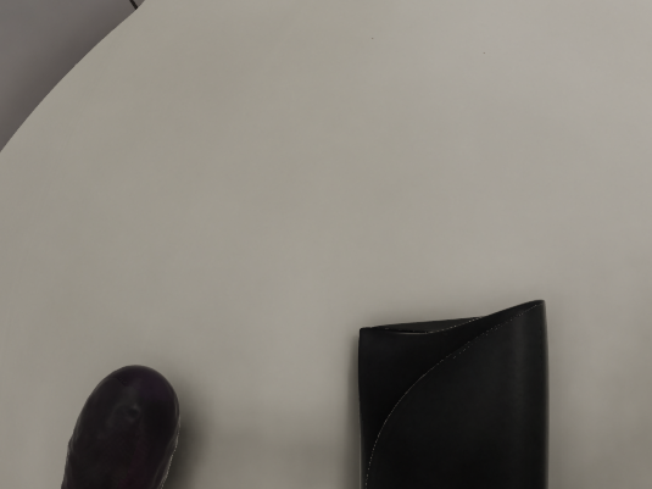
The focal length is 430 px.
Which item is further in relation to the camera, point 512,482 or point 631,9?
point 631,9

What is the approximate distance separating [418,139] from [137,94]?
201mm

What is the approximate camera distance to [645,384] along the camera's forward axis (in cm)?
13.5

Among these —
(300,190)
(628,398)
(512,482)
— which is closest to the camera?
(512,482)

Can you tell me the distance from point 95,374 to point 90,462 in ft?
0.244

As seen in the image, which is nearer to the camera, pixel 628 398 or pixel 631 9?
pixel 628 398

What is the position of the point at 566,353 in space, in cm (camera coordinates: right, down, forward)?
(9.6, 4.3, 15.0)

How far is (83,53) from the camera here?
1.146ft

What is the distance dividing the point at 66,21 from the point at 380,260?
1.200ft

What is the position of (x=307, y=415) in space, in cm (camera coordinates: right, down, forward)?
(-1.0, 6.9, 16.9)

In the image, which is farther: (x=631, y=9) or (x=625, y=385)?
(x=631, y=9)

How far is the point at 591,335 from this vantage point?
0.489 feet

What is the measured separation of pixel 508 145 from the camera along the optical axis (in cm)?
19.1

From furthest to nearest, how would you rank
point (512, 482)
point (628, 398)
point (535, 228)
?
point (535, 228) → point (628, 398) → point (512, 482)

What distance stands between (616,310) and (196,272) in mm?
194

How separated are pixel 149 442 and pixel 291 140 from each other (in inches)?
6.11

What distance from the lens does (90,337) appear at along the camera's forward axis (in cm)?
21.3

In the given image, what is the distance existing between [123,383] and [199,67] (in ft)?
0.666

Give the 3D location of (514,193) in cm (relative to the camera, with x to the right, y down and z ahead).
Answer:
(8.4, -2.5, 18.1)

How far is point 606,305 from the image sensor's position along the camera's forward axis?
15.2cm

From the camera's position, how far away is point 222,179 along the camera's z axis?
0.733ft

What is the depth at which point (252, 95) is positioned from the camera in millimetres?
242

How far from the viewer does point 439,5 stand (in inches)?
9.43
